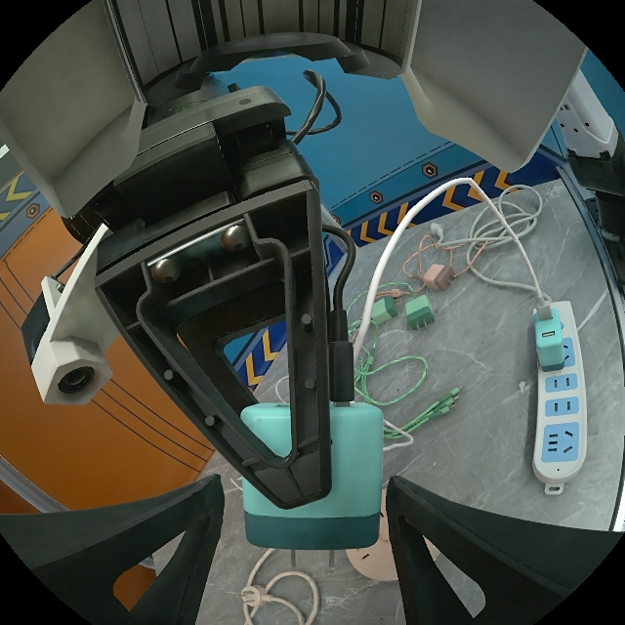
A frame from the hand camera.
**Question:** Quick one: depth of the white power strip at [557, 395]? Measure in cm. No need to be exact. Leave out the unit.
**Answer:** 15

**Question:** If I'm looking through this camera, how far away is the teal plug at [551, 362]? Measure in cm. No need to be exact. Leave out the unit.
**Answer:** 16

**Question:** Determine whether the white charging cable at [359, 338] is located at a distance greater than 7cm from the camera.
**Answer:** yes

**Question:** Which is at a greater distance from the camera, the surface at [160, 441] or the brownish pink plug at [435, 276]?
**Answer:** surface at [160, 441]

**Question:** What's the as-the-crow-flies distance from the surface at [556, 198] to the white power strip at [557, 395]? Measure in cm. No need to be exact. Leave out the unit.
**Answer:** 41

